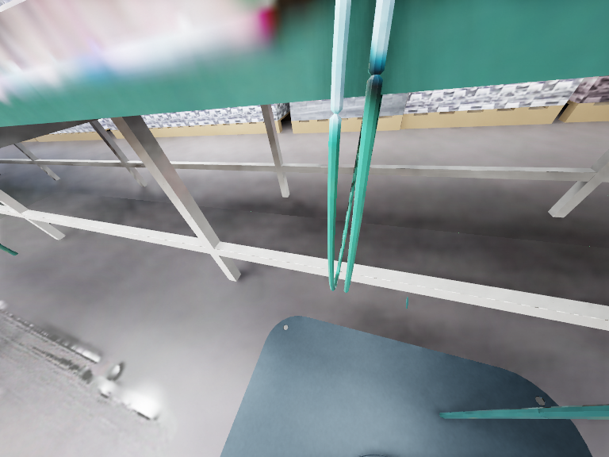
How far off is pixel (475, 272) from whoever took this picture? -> Somewhere near 75.7 cm.
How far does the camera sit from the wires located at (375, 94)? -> Roughly 3.9 cm from the viewpoint.
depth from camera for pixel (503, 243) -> 84.0 cm.
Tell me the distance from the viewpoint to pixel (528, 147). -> Maybe 140.8 cm.
